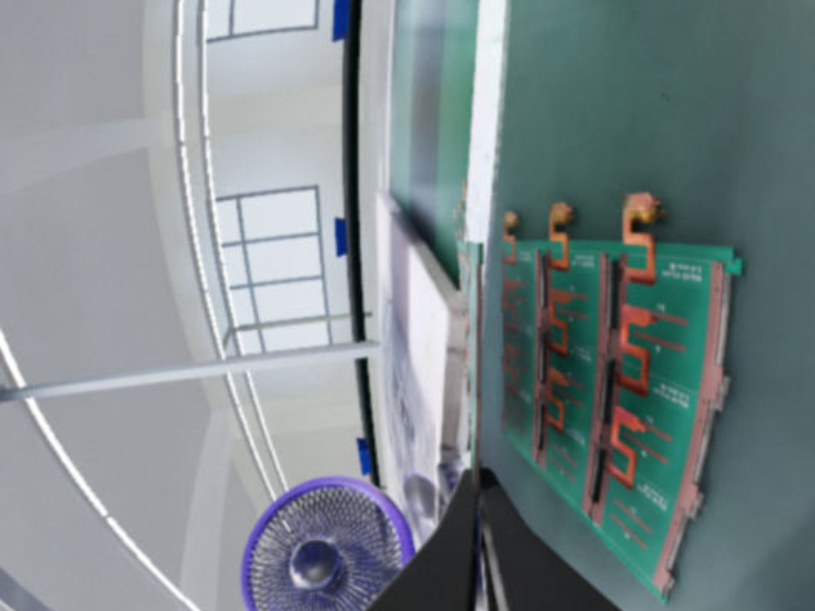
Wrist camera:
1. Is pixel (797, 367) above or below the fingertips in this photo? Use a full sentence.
Pixel (797, 367) appears above the fingertips in the photo.
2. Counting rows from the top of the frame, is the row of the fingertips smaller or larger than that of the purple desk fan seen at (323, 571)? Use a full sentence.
The row number is smaller for the fingertips.
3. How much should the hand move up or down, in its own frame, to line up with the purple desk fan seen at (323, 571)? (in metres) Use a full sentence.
The up/down offset of the purple desk fan seen at (323, 571) from the tool axis, in the gripper frame, is 0.149 metres down.
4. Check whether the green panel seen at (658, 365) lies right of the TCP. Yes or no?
yes
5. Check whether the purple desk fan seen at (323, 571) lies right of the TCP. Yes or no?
no
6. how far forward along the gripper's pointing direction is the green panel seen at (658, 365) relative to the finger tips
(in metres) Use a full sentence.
Looking down the gripper's axis, the fingertips are behind the green panel seen at (658, 365) by 0.017 metres.
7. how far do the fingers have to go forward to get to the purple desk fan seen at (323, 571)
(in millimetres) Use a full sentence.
The gripper's remaining advance to be level with the purple desk fan seen at (323, 571) is 59 millimetres.
